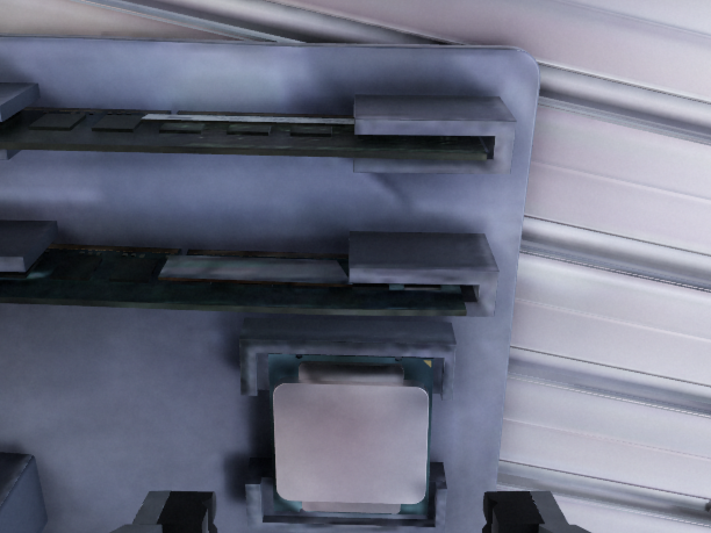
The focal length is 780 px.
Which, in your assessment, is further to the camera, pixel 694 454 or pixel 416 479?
pixel 694 454

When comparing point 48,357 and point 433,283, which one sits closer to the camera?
point 433,283

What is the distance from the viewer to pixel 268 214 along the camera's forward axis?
0.661 ft

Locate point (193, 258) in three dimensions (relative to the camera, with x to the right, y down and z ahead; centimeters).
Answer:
(-4.1, -0.2, 19.8)

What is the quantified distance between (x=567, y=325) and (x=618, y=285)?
0.02 meters

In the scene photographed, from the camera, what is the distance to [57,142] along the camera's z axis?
0.536ft

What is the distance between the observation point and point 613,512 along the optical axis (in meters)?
0.25

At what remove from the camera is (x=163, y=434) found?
0.762ft

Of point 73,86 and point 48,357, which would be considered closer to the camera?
point 73,86

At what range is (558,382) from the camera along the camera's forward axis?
9.17 inches

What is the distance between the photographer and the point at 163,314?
214mm

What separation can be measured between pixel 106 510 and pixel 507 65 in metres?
0.18

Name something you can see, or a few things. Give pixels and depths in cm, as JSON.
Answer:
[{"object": "silver processor chip", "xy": [373, 431], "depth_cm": 21.5}]

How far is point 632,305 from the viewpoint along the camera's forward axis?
22.1cm

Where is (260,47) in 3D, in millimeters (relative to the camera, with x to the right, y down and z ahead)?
(-22, -52, 183)

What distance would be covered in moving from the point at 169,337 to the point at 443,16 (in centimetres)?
11.3

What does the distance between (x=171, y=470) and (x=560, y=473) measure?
123 mm

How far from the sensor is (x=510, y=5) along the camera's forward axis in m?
0.19
